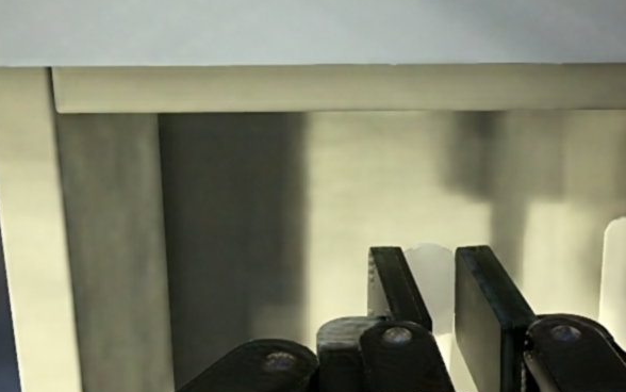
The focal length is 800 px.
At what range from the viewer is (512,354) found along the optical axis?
13.4 cm

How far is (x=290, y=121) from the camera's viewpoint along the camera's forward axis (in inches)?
9.26

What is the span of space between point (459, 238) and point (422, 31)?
0.15 m

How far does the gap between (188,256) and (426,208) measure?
7.5 cm

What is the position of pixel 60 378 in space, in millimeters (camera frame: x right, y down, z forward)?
(-48, 35, 151)

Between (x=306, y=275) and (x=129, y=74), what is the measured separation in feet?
0.42

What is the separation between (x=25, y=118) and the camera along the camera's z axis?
0.14 meters

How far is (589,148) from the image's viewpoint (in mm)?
239

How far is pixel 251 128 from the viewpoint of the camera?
236mm

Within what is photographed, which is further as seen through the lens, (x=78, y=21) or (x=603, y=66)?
(x=603, y=66)

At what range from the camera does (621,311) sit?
251 millimetres

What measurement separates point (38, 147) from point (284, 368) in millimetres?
59

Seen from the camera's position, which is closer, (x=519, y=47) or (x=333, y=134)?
(x=519, y=47)

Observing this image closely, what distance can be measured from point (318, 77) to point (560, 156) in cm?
12.8

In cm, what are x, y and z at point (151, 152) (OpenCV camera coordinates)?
(-4.5, -1.2, 22.4)

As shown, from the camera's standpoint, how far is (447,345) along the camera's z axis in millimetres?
173

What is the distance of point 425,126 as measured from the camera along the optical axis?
23.6 centimetres

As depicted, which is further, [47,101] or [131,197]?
[131,197]

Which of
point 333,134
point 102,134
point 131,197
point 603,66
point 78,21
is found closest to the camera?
point 78,21

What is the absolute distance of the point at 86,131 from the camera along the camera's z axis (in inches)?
6.14

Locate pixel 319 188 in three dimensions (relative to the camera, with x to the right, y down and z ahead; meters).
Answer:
(0.002, -0.002, 0.242)

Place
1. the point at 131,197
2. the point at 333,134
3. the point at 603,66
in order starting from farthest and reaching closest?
1. the point at 333,134
2. the point at 131,197
3. the point at 603,66

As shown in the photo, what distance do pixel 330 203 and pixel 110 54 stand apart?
0.465 ft
